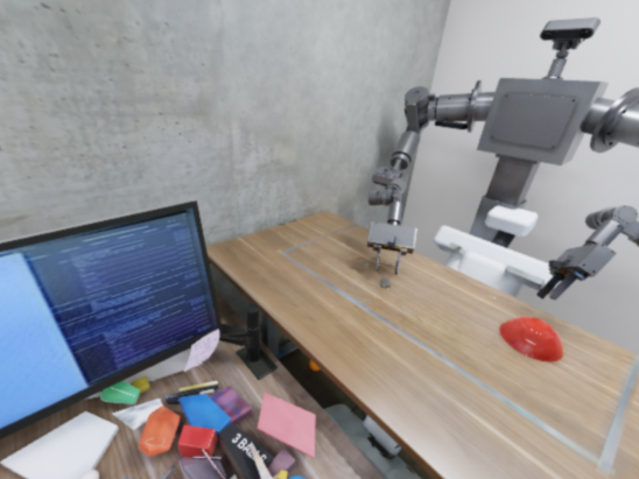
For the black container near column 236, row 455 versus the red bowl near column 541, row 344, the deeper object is the red bowl.
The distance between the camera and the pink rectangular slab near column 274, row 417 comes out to 70.6 cm.
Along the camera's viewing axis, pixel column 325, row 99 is 140.8 cm out.
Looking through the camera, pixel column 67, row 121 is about 81.4 cm away.
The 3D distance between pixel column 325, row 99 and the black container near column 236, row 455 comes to 136.3 cm.
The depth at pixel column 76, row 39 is 77.2 cm.
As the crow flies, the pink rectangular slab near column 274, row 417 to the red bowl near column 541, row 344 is 73.8 cm.
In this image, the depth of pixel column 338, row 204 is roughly 175.0 cm.
